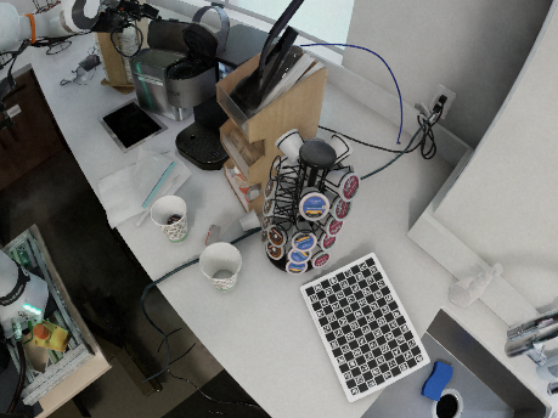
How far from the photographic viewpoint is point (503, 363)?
62.5 cm

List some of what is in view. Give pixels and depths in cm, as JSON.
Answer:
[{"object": "white paper napkin", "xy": [111, 191], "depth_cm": 83.4}, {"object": "black serving utensil", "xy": [248, 96], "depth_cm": 60.5}, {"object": "paper cup", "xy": [225, 266], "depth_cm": 71.8}, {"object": "checkerboard calibration board", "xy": [376, 340], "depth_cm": 61.8}]

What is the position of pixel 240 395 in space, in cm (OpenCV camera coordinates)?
(-17.7, 89.0, 127.1)

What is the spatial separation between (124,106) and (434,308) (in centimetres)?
129.2

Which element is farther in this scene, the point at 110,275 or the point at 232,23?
the point at 110,275

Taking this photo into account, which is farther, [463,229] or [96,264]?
[96,264]

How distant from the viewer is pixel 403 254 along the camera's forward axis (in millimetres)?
797

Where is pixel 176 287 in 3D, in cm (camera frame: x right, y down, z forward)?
(-24.4, 19.0, 69.5)

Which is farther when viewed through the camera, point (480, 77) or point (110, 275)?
point (110, 275)

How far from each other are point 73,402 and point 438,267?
1.52m

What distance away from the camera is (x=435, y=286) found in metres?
0.75

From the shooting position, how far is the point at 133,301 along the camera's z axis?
1484 mm

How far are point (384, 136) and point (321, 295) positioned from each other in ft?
2.22

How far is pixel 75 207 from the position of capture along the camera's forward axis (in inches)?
70.42

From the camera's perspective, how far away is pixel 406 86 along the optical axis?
1022mm

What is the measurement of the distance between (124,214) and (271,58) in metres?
0.57

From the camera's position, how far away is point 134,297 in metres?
1.50

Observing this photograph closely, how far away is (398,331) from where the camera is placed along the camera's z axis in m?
0.62
